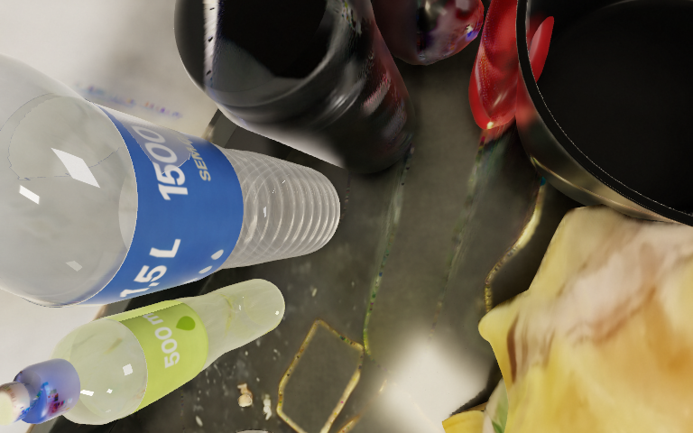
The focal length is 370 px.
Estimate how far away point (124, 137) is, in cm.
14.2
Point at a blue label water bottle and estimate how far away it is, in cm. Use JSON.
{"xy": [78, 241], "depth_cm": 12.7}
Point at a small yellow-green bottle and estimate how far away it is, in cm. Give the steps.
Location: (179, 341)
Opposite edges: (125, 312), (155, 401)
Span in the image = √((155 - 125)² + (401 - 312)²) = 94 px
True span ≈ 5.9 cm
Depth = focal length × true span / span in the image = 370 × 5.9 / 94 = 23.2 cm
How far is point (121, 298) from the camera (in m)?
0.157
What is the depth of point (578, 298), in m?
0.226
